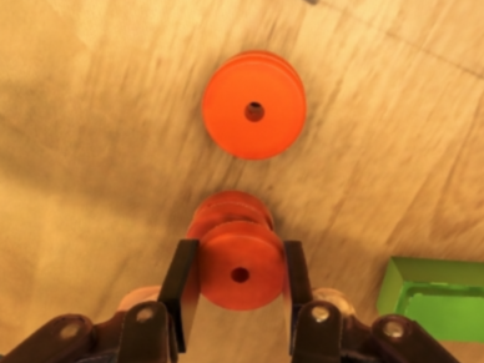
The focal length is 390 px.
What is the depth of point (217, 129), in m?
0.140
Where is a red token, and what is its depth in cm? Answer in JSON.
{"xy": [228, 129], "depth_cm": 14.0}
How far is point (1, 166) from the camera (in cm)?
16.8
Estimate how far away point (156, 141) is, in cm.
16.3
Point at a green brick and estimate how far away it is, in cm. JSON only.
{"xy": [482, 307], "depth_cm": 17.3}
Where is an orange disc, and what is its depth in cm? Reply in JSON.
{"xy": [250, 283], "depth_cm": 14.9}
